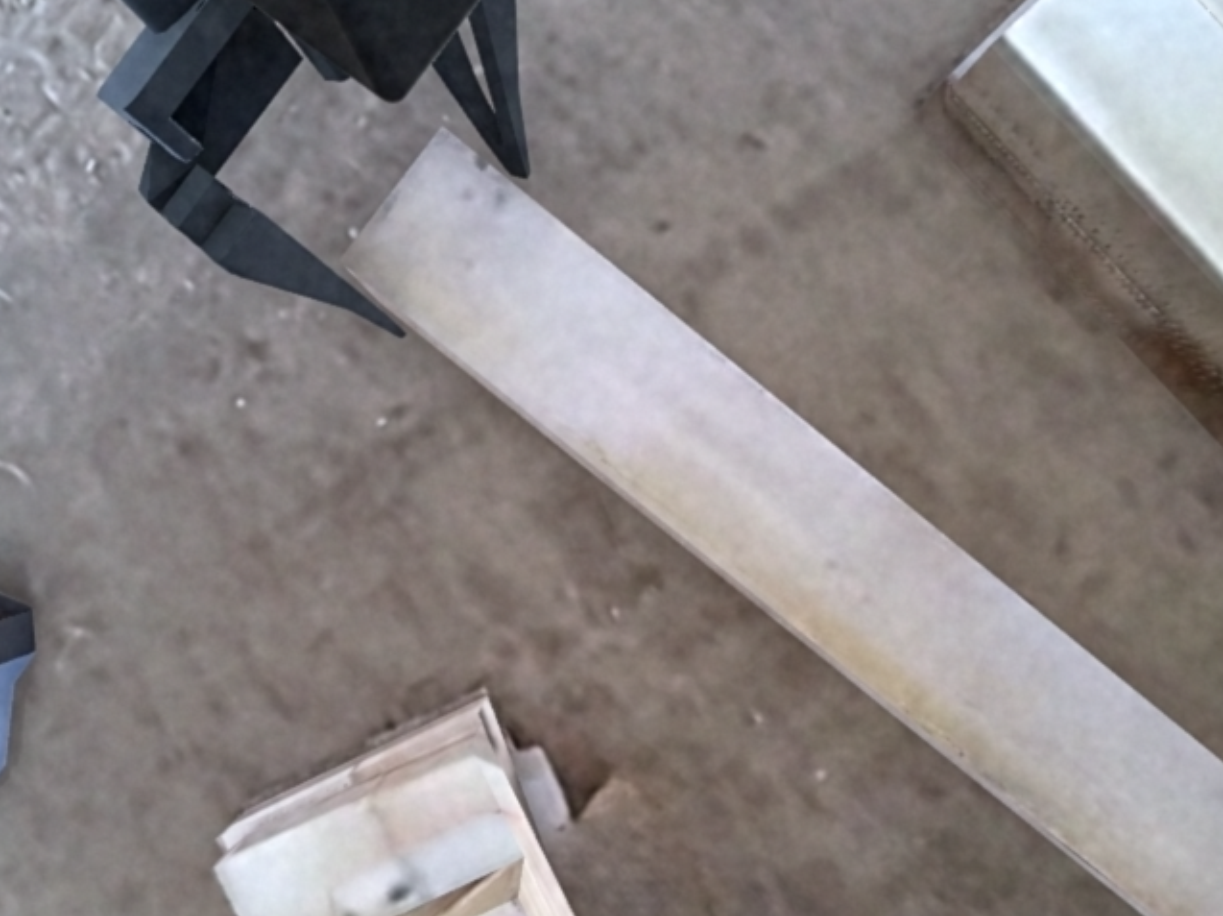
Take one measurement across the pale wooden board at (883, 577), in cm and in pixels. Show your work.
Real size ~ 7.7 cm
Edges: (822, 654), (928, 522)
Size in the image = sqrt((928 - 822)**2 + (654 - 522)**2) = 169 px
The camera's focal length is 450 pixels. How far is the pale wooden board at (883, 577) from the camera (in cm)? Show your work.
Depth = focal length * real size / size in the image = 450 * 7.7 / 169 = 20.5 cm
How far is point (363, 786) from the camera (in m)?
0.22
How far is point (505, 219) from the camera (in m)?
0.20
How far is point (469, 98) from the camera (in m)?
0.18
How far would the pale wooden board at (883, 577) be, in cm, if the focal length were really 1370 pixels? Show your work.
Depth = focal length * real size / size in the image = 1370 * 7.7 / 169 = 62.4 cm
